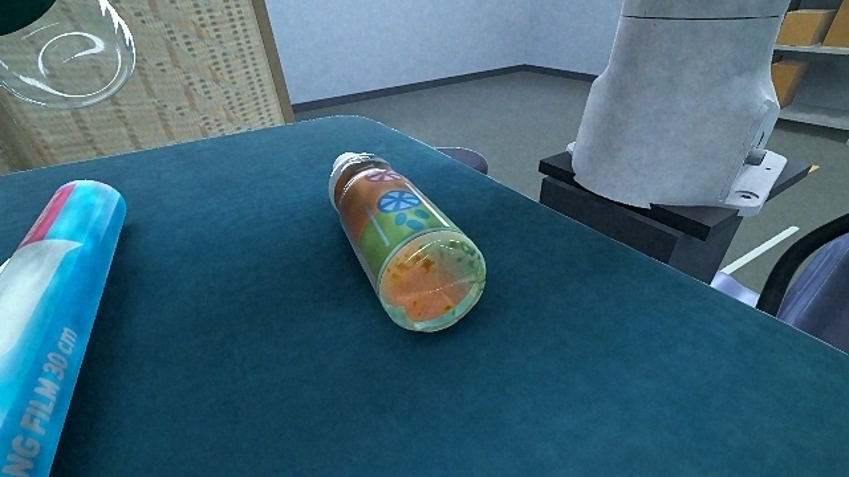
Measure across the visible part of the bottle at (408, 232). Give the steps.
Actual size ≈ 5.7 cm
Edges: (366, 274), (435, 206)
Apparent size = √((435 − 366)² + (274 − 206)²) = 97 px
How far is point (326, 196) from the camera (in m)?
0.38
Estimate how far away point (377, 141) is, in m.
0.51
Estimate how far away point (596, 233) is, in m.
0.31
